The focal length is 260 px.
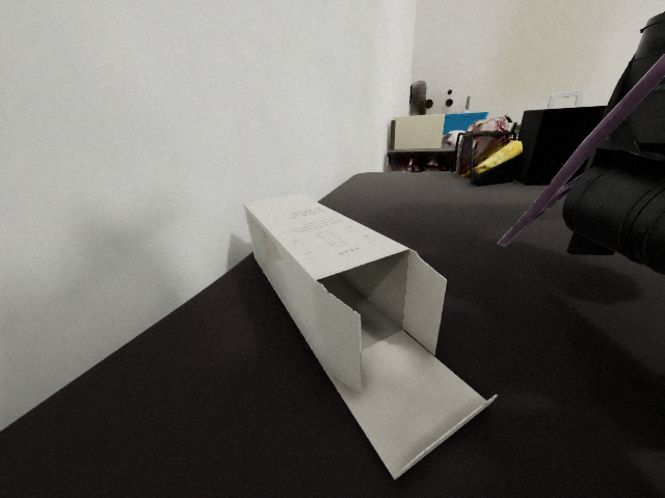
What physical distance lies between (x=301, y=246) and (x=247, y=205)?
0.122 m

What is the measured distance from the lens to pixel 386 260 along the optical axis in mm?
183

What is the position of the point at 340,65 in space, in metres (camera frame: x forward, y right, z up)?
(0.582, 0.017, 0.410)

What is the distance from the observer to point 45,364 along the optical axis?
16.3 centimetres

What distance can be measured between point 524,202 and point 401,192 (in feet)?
0.683

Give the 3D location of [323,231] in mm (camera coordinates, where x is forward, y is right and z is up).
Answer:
(190, -6, 13)

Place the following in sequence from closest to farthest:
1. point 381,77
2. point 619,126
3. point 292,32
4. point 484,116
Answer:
point 619,126 < point 292,32 < point 381,77 < point 484,116

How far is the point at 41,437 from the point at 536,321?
1.017ft

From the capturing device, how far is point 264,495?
0.109m

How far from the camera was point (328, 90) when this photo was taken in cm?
53.6

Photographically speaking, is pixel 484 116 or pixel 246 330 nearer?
pixel 246 330

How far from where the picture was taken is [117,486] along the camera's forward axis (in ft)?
0.378

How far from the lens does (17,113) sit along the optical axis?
0.141 m

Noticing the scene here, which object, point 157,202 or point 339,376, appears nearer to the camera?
point 339,376

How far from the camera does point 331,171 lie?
0.600 metres

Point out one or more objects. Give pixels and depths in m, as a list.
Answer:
- white open cardboard box (300, 243): 0.174 m

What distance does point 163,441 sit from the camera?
131 millimetres

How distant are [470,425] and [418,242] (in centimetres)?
21.7
